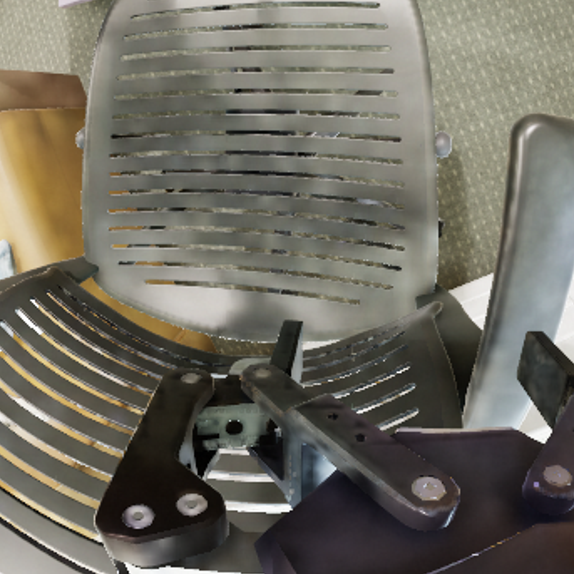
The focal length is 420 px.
sensor-to-point at (106,273) distance = 57.6 cm.
3D dist the point at (533,181) to the point at (539,151) = 1.8 cm.
distance from camera to the point at (14,568) = 23.4 cm.
distance between the point at (14,568) and the point at (437,504) = 35.2 cm.
the point at (521,179) distance from lens = 20.7 cm.
the point at (228,429) camera distance = 11.1 cm.
farther object (the point at (437,504) | the point at (533,181)) = The point at (533,181).
